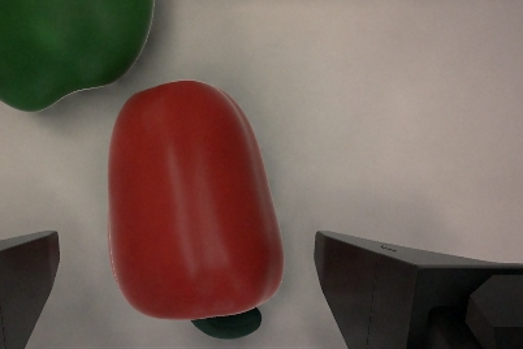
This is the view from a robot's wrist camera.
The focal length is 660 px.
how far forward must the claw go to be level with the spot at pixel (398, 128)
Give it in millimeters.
41
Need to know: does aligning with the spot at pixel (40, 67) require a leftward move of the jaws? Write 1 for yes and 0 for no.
1
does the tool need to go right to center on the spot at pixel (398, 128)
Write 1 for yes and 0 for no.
1
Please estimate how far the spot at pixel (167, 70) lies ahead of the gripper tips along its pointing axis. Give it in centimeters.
5.5
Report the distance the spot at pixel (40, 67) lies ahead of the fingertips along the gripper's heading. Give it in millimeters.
14
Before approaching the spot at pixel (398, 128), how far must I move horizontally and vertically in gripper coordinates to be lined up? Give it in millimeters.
right 77, up 26
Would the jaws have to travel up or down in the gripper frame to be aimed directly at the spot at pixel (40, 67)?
up
